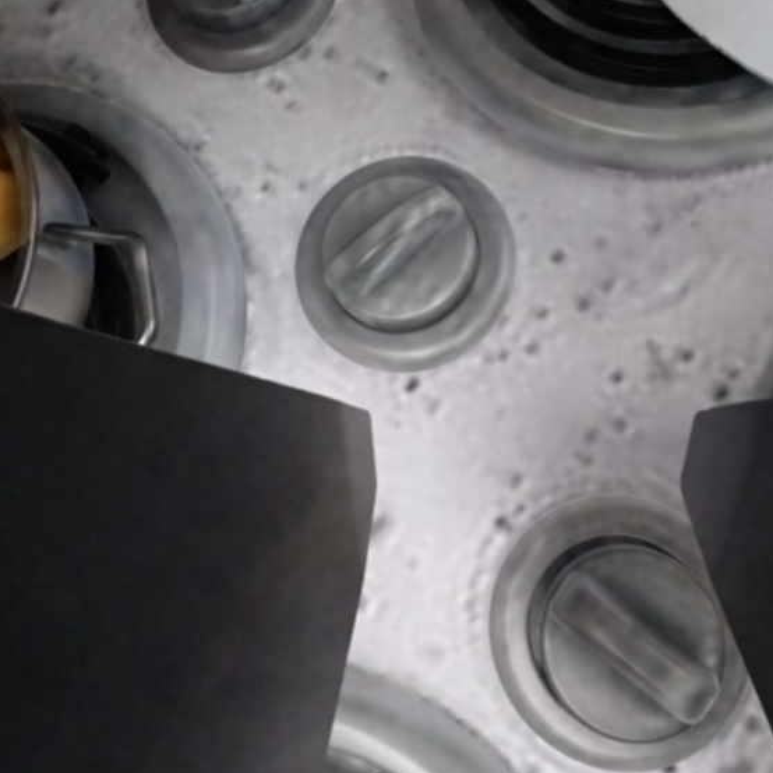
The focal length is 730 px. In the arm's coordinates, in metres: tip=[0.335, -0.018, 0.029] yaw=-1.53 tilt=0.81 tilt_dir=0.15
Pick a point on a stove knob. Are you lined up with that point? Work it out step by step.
Stove knob: pixel (636, 683)
Spot straight below the gripper: (543, 472)
Gap right in the picture ≈ 0.016 m
Gap up in the picture ≈ -0.039 m
Picture right, in the arm's axes = (cos(yaw), sin(yaw)) = (cos(-1.53), sin(-1.53)) = (0.041, -0.999)
Picture up, in the arm's axes = (-sin(yaw), cos(yaw)) = (0.999, 0.041)
Move = gap right × picture right + gap up × picture up = 0.016 × (0.041, -0.999) + (-0.039) × (0.999, 0.041) = (-0.038, -0.018) m
Target = tip + move = (0.335, -0.018) + (-0.038, -0.018) = (0.297, -0.036) m
Length of the move = √((-0.038)² + (-0.018)²) = 0.042 m
Lined up (within 0.02 m)? 0.042 ≥ 0.02, so no
